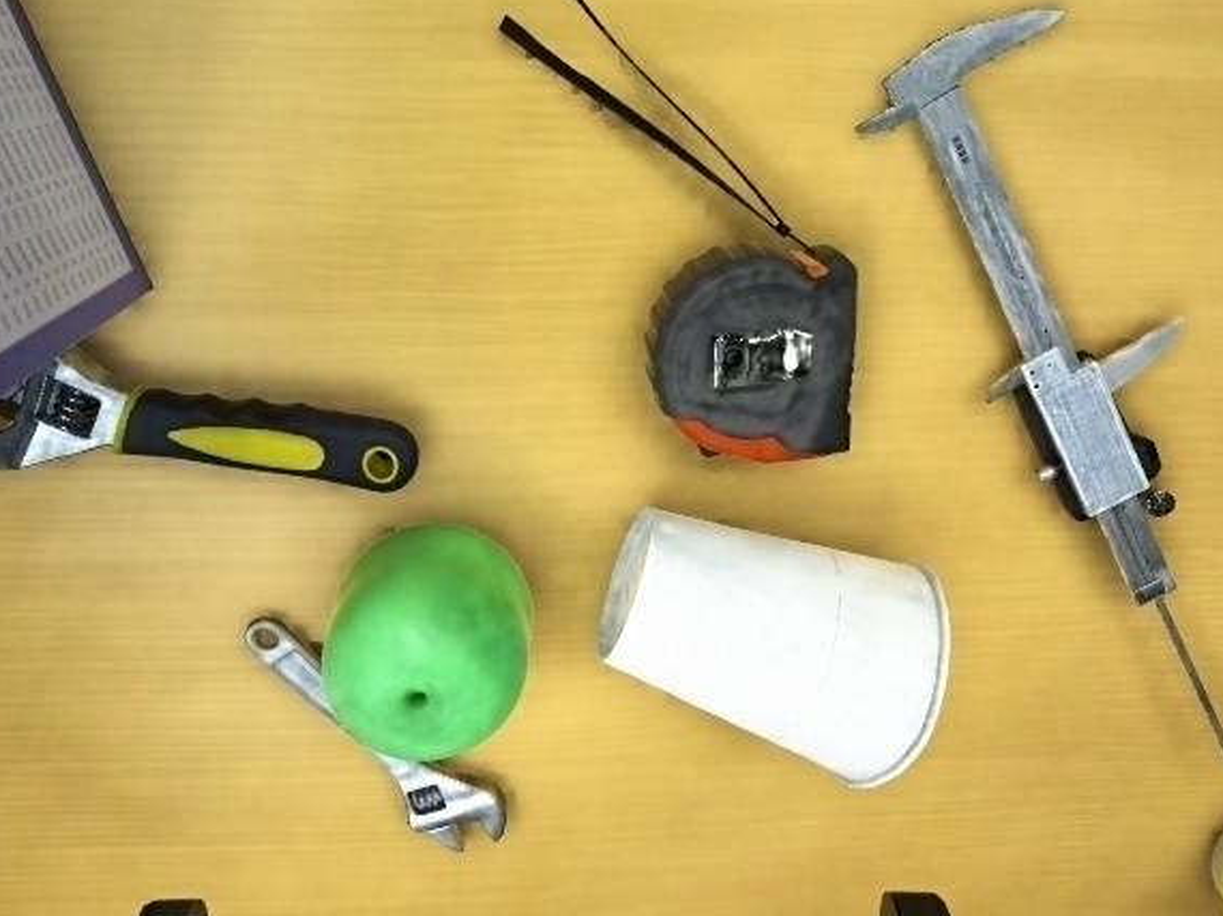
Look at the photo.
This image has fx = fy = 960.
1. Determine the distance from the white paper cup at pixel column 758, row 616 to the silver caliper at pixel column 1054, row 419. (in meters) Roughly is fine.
Approx. 0.14 m
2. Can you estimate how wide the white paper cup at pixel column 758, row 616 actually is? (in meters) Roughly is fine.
Approx. 0.07 m
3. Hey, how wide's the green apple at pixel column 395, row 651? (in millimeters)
Approx. 72 mm
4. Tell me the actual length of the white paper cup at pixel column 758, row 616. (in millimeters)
Approx. 130 mm
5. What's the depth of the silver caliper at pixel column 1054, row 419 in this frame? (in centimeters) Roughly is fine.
Approx. 36 cm
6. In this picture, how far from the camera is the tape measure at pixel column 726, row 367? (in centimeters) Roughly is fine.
Approx. 32 cm
